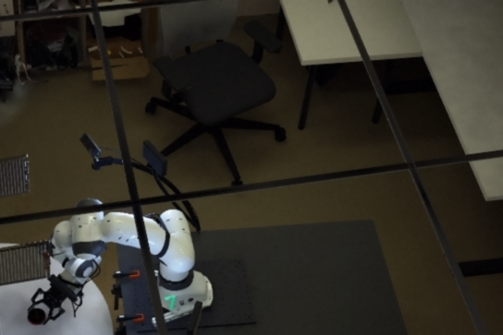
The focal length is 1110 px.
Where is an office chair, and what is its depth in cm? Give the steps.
Location: (208, 87)
Opposite edges: (163, 95), (276, 91)
Size in pixels = sqrt((276 - 163)^2 + (95 - 91)^2) = 113 px
Physical size: about 57.3 cm
Distance from the camera = focal length * physical size / size in pixels = 1110 * 57.3 / 113 = 562.9 cm
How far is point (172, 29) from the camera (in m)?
5.477
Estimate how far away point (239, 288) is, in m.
4.305
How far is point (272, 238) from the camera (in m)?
4.492
